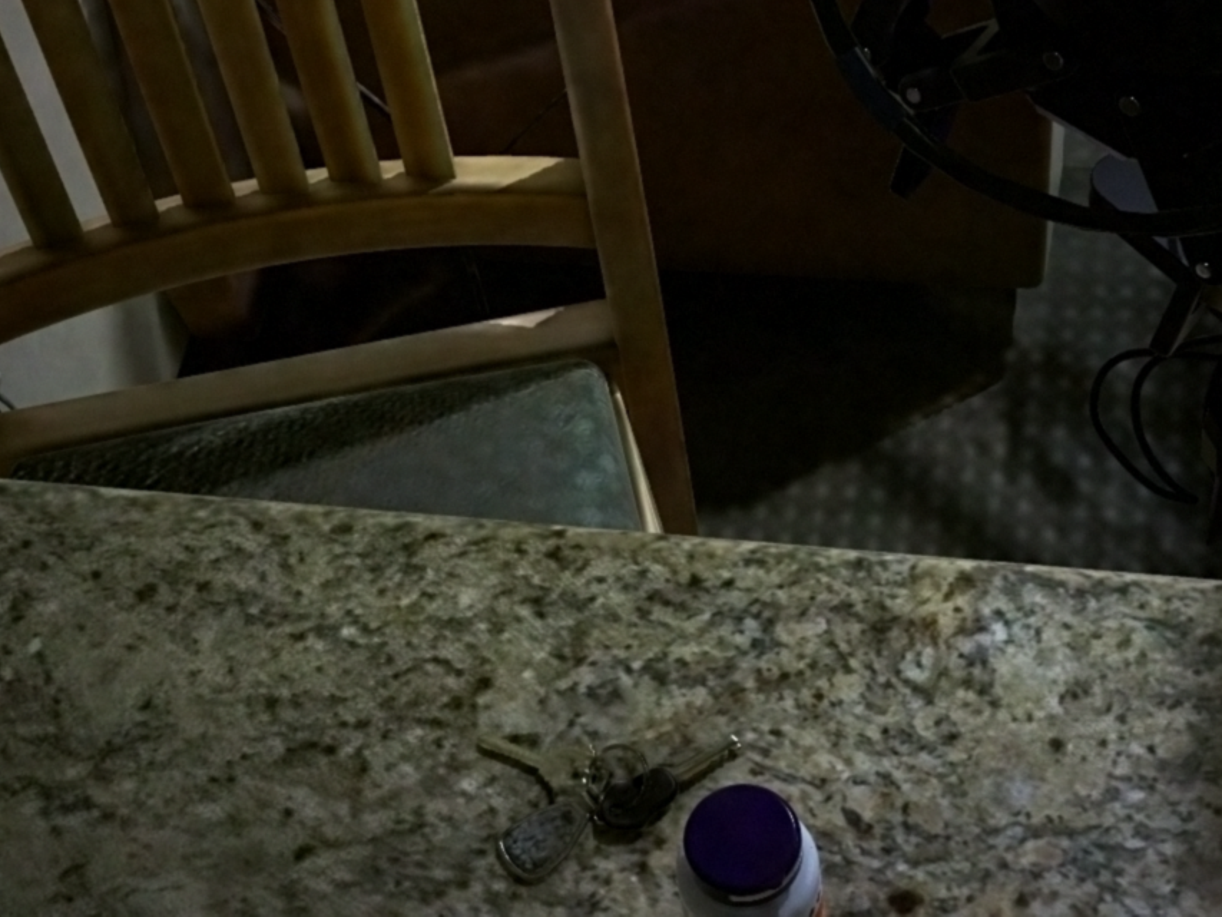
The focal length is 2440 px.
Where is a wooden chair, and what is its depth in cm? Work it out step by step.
Position in the image: (470, 391)
Opposite edges: (2, 176), (641, 176)
Size in pixels = 641 - 2 = 639 px
Physical size: about 37.3 cm
Depth = focal length * physical size / size in pixels = 2440 * 37.3 / 639 = 142.4 cm
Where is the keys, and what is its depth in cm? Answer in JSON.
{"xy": [547, 844], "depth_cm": 94.5}
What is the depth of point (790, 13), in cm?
191.2
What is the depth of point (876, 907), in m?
0.921
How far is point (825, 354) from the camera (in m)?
2.266
